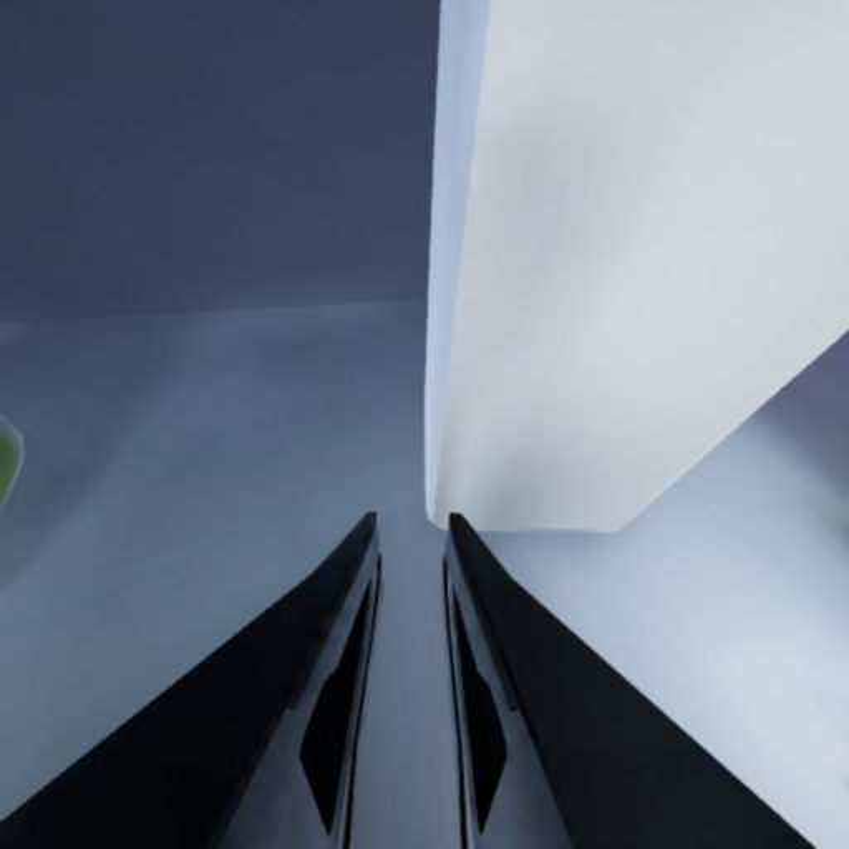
How big a vertical shift, in the gripper frame, aims the gripper at the spot at (14, 451)? Report lengths in centimetres. Digits only. Use signs: + is down. -1.5
The spot at (14, 451) is on the left or the right of the end effector? left
